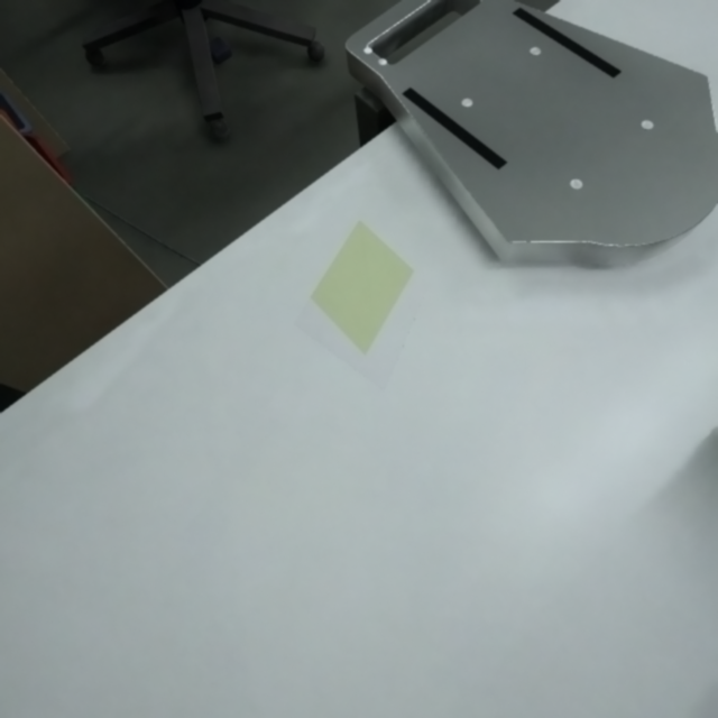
Which is at less depth: the chair at pixel (233, 11) or the yellow-green sticky note at pixel (370, 337)? Answer in JSON.
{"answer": "yellow-green sticky note"}
Say which is more distant from the camera: the spot at (248, 714) or the spot at (572, 331). Answer in JSON.
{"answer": "spot at (572, 331)"}
distance camera the grey metal plate at pixel (581, 186)
(in inches) Answer in JSON.
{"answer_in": 12.1}
How much farther into the scene does the spot at (43, 264) lie than the spot at (471, 191) in inches? Answer in JSON.
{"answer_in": 13.0}
Give the depth of the spot at (125, 421) relative to the camera. (in inches) Answer in JSON.
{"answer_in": 11.9}
Camera-to-spot at (163, 660) range in inches? Answer in JSON.
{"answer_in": 10.1}
